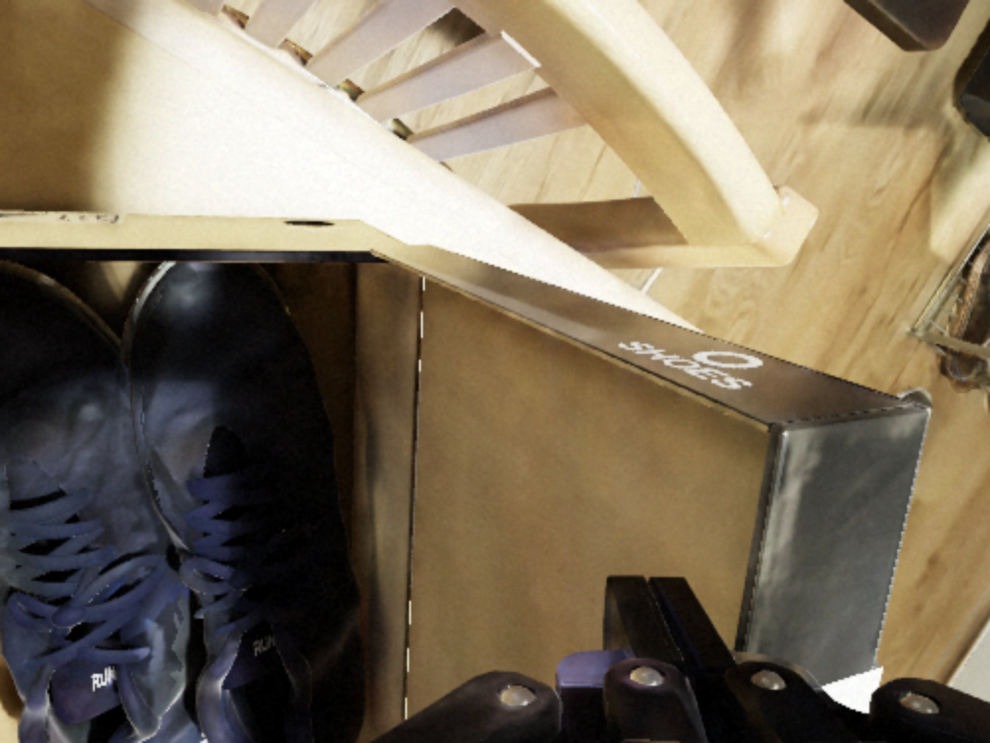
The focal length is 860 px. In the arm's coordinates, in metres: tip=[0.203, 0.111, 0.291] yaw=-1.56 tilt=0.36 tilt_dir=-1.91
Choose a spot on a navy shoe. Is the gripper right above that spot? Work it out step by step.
Navy shoe: pixel (222, 372)
Where the gripper would land: (334, 299)
Offset right in the picture ≈ -0.063 m
Offset up in the picture ≈ -0.020 m
Picture right, in the arm's axes = (cos(yaw), sin(yaw)) = (cos(-1.56), sin(-1.56)) = (0.011, -1.000)
Picture up, in the arm's axes = (-sin(yaw), cos(yaw)) = (1.000, 0.011)
Move = offset right · picture right + offset up · picture up = -0.063 · (0.011, -1.000) + (-0.020) · (1.000, 0.011) = (-0.021, 0.063) m
Target = tip + move = (0.203, 0.111) + (-0.021, 0.063) = (0.182, 0.174) m
Length of the move = √((-0.021)² + 0.063²) = 0.066 m
Lined up (within 0.02 m)? 0.066 ≥ 0.02, so no
